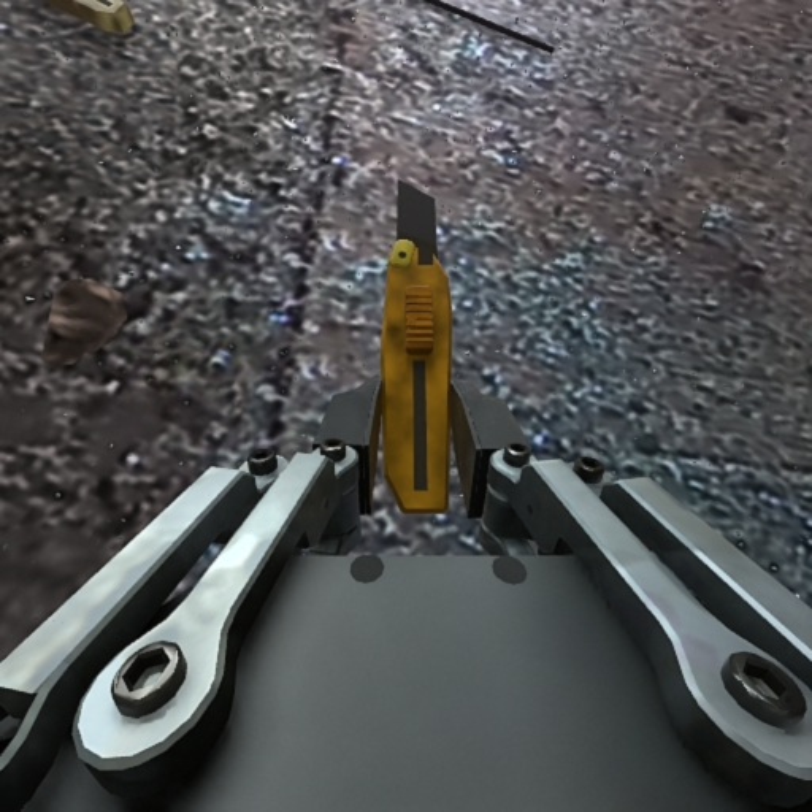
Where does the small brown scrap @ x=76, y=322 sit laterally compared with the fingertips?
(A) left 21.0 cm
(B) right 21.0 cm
(A)
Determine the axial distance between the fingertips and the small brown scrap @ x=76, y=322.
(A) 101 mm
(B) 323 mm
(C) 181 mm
(A)
